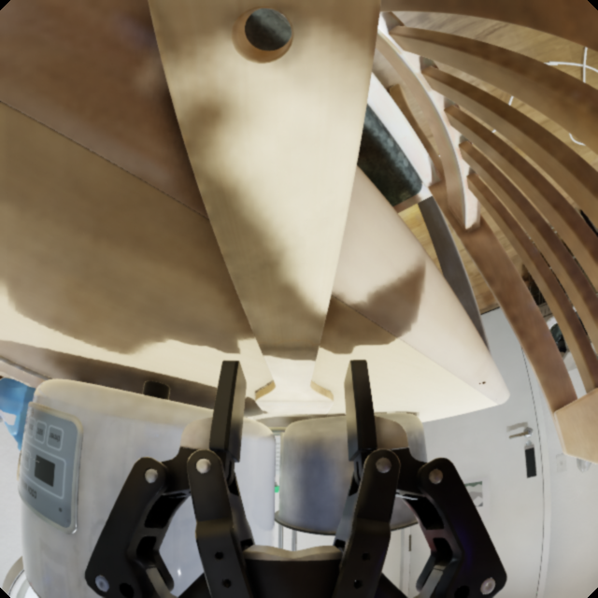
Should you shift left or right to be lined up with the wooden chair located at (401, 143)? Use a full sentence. Relative to the end effector, the wooden chair falls on the right.
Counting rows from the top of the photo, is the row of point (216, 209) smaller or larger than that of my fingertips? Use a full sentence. The row number is smaller for point (216, 209).
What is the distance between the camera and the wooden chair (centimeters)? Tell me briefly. The wooden chair sits 35 centimetres from the camera.
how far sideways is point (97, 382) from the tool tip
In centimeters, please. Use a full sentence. Relative to the jaws, the side-to-side position of point (97, 382) is 20 centimetres to the left.
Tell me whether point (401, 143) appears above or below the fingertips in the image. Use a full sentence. Point (401, 143) appears above the fingertips in the image.
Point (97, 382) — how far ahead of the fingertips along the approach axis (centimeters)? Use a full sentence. Looking down the gripper's axis, the fingertips are behind point (97, 382) by 4 centimetres.
